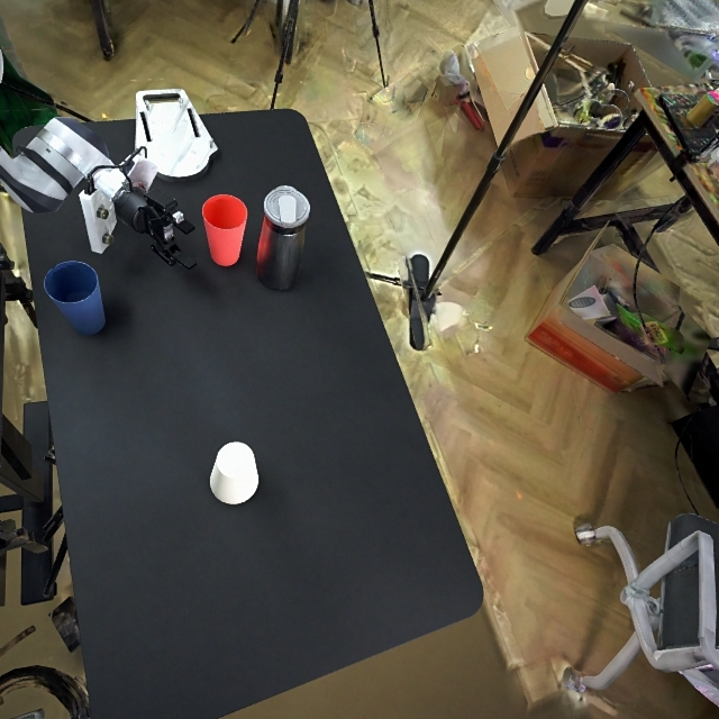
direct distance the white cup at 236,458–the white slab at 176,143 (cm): 82.0
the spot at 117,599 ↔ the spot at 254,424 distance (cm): 37.8
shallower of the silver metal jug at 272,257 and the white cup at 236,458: white cup
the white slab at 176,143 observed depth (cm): 134.8
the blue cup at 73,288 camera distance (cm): 108.5
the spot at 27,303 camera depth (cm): 119.6
